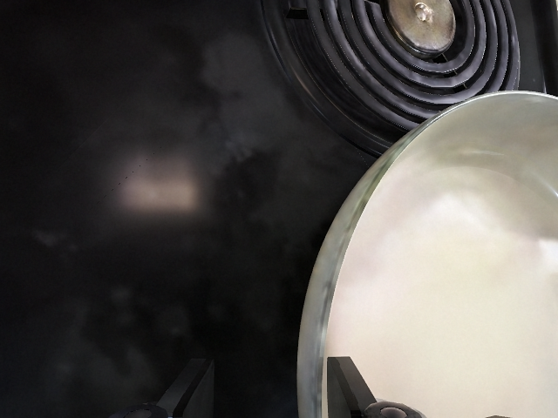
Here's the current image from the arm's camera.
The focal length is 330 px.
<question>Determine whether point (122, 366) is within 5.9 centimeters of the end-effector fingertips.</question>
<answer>no</answer>
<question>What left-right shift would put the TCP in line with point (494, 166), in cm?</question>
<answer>15.2 centimeters to the right</answer>
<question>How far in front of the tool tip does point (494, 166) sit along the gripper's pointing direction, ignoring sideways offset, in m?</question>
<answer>approximately 0.107 meters</answer>
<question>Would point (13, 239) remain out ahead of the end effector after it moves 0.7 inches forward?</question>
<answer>yes</answer>
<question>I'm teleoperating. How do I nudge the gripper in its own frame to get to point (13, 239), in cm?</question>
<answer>11.7 centimeters to the left, 5.0 centimeters up, 3.2 centimeters forward</answer>
